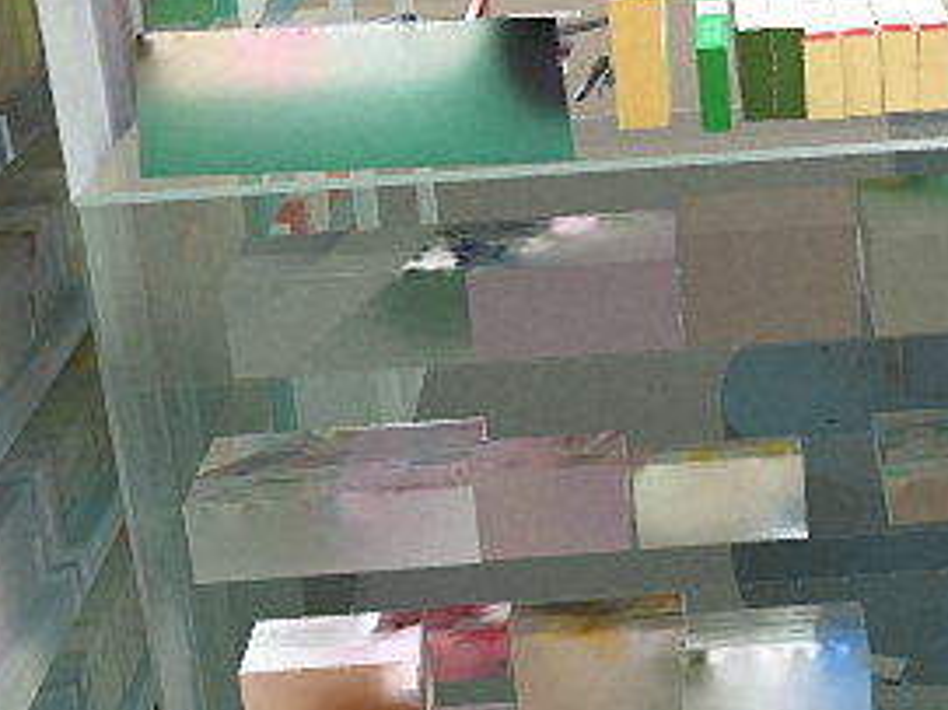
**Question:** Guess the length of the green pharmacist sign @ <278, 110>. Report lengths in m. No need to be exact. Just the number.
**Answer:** 0.3

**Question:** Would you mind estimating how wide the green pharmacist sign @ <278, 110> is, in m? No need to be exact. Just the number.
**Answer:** 0.1

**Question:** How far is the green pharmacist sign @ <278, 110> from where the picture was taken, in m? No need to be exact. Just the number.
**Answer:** 1.4

